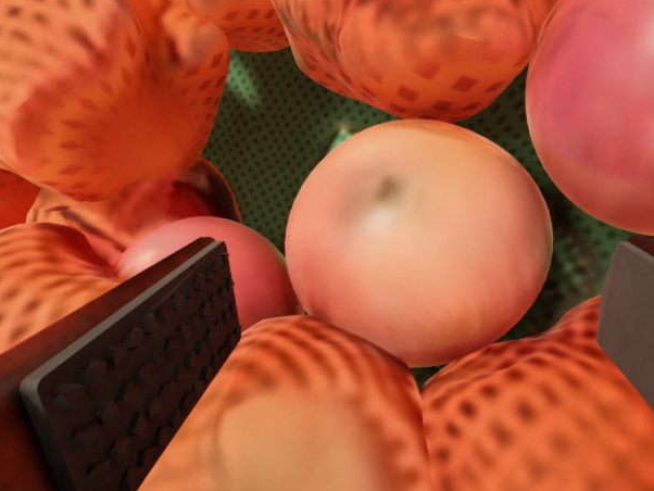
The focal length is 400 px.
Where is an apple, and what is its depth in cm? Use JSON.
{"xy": [432, 209], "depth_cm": 10.1}
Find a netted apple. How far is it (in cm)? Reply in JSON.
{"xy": [85, 90], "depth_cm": 11.8}
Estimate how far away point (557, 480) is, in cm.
8.6
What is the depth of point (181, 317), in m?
0.071
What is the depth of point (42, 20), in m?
0.111
